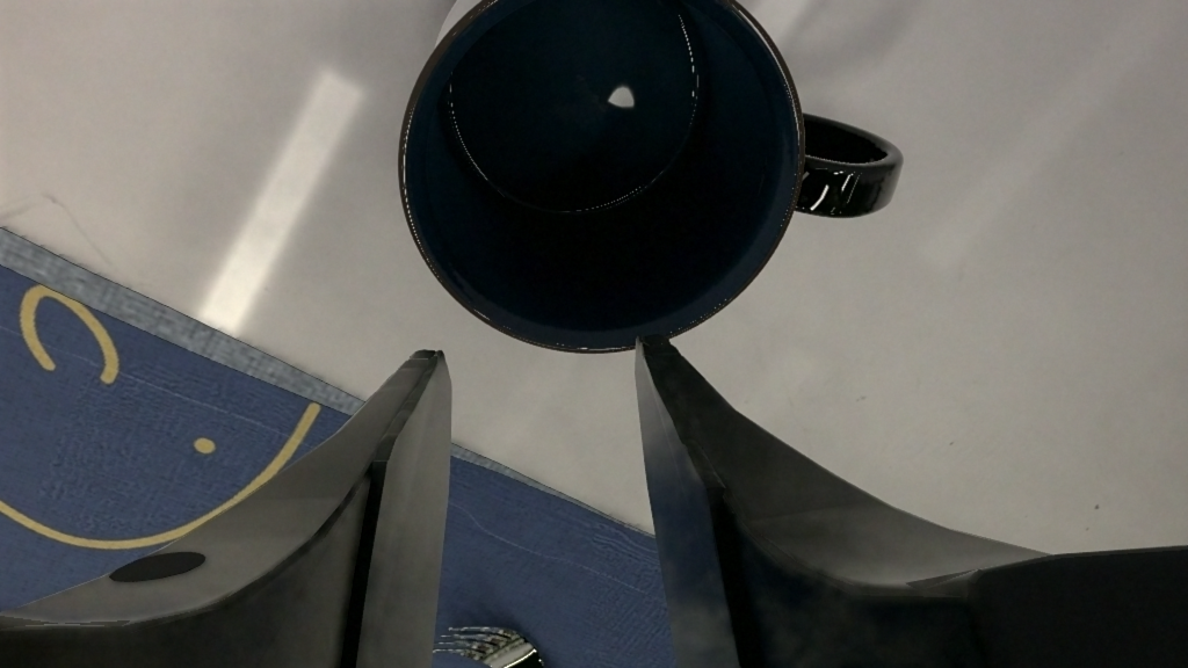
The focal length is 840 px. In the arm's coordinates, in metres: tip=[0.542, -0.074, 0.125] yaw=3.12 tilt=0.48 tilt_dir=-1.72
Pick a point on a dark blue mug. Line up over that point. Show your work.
Dark blue mug: pixel (671, 179)
Spot straight below the gripper: (511, 115)
Offset right in the picture ≈ 0.050 m
Offset up in the picture ≈ -0.023 m
Picture right, in the arm's axes = (cos(yaw), sin(yaw)) = (cos(3.12), sin(3.12)) = (-1.000, 0.022)
Picture up, in the arm's axes = (-sin(yaw), cos(yaw)) = (-0.022, -1.000)
Move = offset right · picture right + offset up · picture up = 0.050 · (-1.000, 0.022) + (-0.023) · (-0.022, -1.000) = (-0.049, 0.024) m
New position = tip + move = (0.542, -0.074) + (-0.049, 0.024) = (0.493, -0.050) m
Length of the move = √((-0.049)² + 0.024²) = 0.055 m
Lined up already (within 0.02 m)? 0.055 ≥ 0.02, so no
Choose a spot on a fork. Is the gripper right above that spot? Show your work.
Fork: pixel (513, 648)
Spot straight below the gripper: (511, 115)
Offset right in the picture ≈ -0.018 m
Offset up in the picture ≈ -0.239 m
Picture right, in the arm's axes = (cos(yaw), sin(yaw)) = (cos(3.12), sin(3.12)) = (-1.000, 0.022)
Picture up, in the arm's axes = (-sin(yaw), cos(yaw)) = (-0.022, -1.000)
Move = offset right · picture right + offset up · picture up = -0.018 · (-1.000, 0.022) + (-0.239) · (-0.022, -1.000) = (0.023, 0.239) m
New position = tip + move = (0.542, -0.074) + (0.023, 0.239) = (0.565, 0.165) m
Length of the move = √(0.023² + 0.239²) = 0.240 m
Lined up (within 0.02 m)? 0.240 ≥ 0.02, so no
